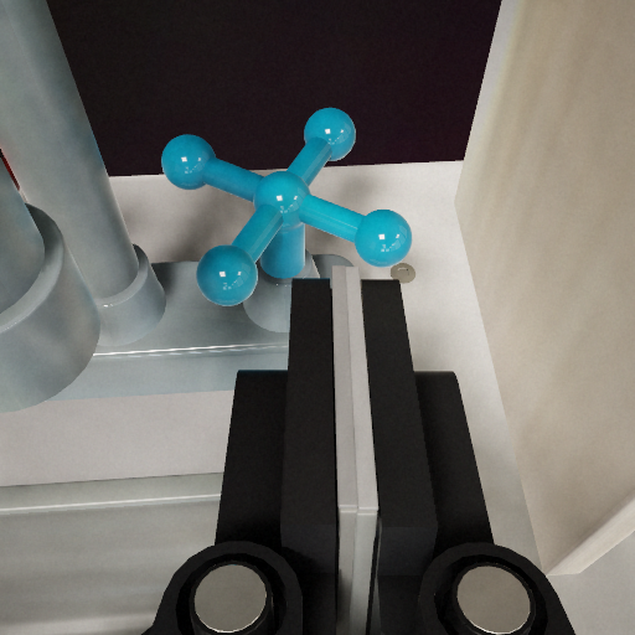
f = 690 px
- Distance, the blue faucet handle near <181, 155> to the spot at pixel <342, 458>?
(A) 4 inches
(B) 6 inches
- A
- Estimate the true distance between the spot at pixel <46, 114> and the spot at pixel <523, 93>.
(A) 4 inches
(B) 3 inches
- A
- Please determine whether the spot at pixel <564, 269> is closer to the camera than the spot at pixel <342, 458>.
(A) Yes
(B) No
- B
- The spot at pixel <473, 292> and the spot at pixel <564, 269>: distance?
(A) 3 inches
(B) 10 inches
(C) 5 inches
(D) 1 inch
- A
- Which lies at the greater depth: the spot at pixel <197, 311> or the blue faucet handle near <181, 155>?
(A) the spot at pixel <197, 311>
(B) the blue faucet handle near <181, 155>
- A
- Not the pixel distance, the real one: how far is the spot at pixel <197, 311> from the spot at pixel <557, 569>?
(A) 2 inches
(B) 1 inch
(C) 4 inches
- C
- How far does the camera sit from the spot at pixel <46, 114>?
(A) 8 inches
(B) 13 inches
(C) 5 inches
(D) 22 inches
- C
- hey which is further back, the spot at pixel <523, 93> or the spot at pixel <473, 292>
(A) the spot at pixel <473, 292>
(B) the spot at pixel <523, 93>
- A
